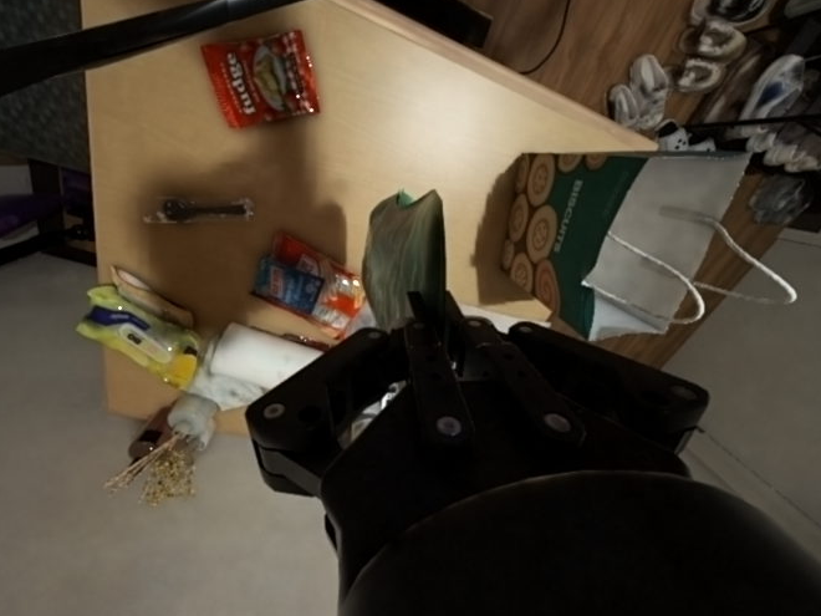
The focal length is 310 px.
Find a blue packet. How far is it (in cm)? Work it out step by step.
Pixel: (294, 293)
Endpoints: (258, 275), (318, 297)
Span in the image = √((318 - 258)² + (297 - 275)²) = 64 px
Real span ≈ 11.9 cm
Depth = focal length · real span / span in the image = 310 · 11.9 / 64 = 57.6 cm
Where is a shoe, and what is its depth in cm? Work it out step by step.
Pixel: (776, 97)
Endpoints: (757, 79), (790, 104)
Span in the image = √((790 - 757)² + (104 - 79)²) = 41 px
Real span ≈ 12.4 cm
Depth = focal length · real span / span in the image = 310 · 12.4 / 41 = 93.8 cm
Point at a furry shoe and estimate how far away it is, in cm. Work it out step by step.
Pixel: (708, 34)
Endpoints: (680, 31), (742, 52)
Span in the image = √((742 - 680)² + (52 - 31)²) = 65 px
Real span ≈ 23.6 cm
Depth = focal length · real span / span in the image = 310 · 23.6 / 65 = 112.6 cm
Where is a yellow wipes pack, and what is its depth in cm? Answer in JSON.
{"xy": [176, 349], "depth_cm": 61.7}
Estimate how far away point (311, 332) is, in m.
0.679
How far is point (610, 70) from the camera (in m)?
1.140
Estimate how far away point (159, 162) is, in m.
0.513
